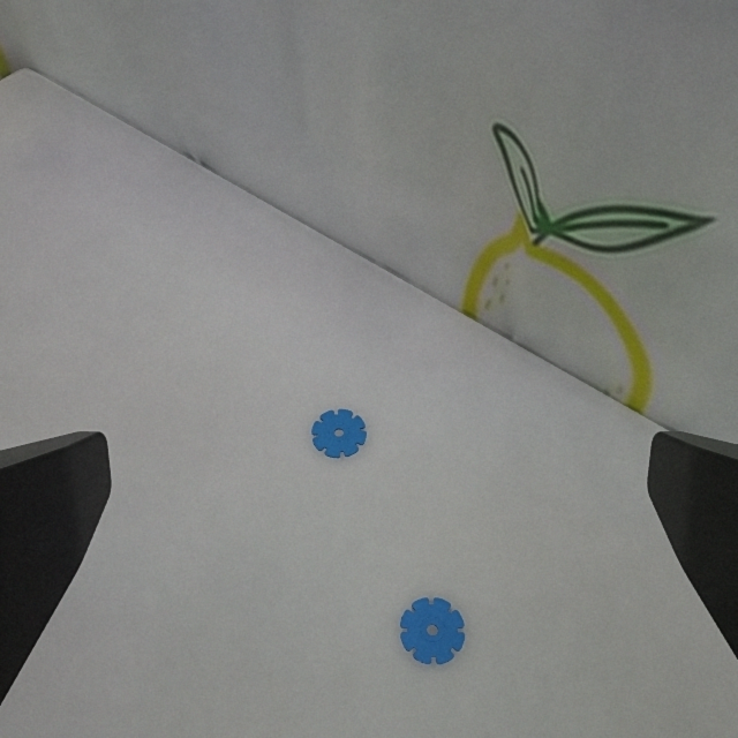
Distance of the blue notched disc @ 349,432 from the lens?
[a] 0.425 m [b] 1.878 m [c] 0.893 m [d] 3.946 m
[a]

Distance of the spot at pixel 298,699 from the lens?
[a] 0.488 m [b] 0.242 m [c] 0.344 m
[c]

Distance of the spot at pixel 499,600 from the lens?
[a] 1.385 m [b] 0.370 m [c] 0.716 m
[b]

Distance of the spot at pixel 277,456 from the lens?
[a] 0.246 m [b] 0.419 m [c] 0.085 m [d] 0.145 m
[b]

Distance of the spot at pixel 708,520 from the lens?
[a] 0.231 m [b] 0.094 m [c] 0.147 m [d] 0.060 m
[b]

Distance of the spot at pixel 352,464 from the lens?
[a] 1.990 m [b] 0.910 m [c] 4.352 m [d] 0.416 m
[d]

